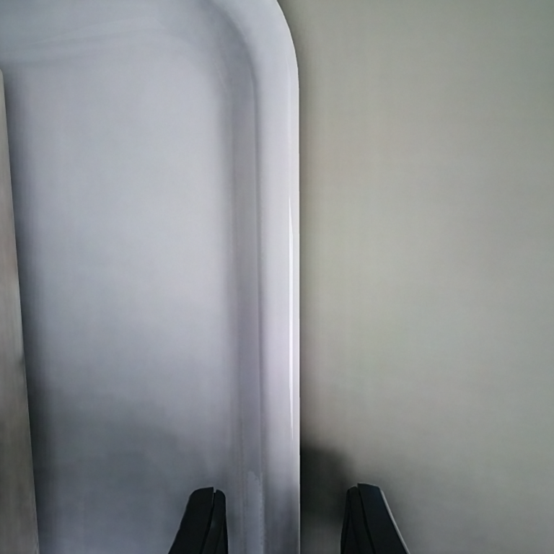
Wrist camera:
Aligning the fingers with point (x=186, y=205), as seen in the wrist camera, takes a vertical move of 0.06 m up.
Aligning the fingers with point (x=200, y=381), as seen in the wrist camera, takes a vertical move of 0.02 m up.
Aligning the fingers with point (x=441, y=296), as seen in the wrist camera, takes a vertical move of 0.04 m up.
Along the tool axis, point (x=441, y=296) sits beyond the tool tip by 0.02 m.
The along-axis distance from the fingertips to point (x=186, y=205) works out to 0.04 m.
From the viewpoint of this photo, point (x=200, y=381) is 0.11 m away.
